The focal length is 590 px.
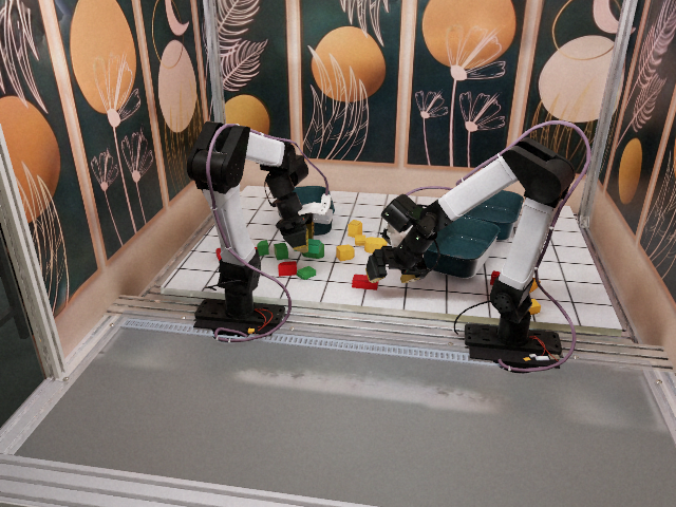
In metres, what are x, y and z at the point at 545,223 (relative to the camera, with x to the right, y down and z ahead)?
(0.389, -0.056, 1.110)

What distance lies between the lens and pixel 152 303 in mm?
1423

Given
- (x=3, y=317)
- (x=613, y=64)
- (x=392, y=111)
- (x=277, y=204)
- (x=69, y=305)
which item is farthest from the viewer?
(x=3, y=317)

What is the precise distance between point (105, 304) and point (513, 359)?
93.1 centimetres

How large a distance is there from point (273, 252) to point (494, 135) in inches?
31.61

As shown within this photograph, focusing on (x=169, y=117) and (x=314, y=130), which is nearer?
(x=169, y=117)

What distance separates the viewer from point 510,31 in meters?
1.723

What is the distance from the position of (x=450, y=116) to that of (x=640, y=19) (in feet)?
1.870

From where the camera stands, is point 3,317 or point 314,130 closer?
point 314,130

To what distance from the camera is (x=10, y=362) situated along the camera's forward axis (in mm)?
2448

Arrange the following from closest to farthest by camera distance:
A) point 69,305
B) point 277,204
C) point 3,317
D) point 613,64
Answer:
point 69,305
point 277,204
point 613,64
point 3,317

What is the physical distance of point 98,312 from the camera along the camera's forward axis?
1.366 metres

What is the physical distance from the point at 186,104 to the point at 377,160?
2.080 feet

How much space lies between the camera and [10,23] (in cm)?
101.5

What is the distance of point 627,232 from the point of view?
155.8 cm

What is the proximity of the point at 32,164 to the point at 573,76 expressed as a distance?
4.809 feet

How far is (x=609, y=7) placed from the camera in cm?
165.3

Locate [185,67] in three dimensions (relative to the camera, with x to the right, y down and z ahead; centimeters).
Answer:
(-44.5, -54.3, 172.7)

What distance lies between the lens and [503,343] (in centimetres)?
125.7

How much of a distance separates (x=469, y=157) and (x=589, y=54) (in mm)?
452

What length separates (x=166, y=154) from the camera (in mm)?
1649

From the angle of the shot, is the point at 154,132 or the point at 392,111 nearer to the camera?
the point at 154,132

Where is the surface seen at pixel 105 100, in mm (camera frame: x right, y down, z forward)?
(-521, -341, 1325)
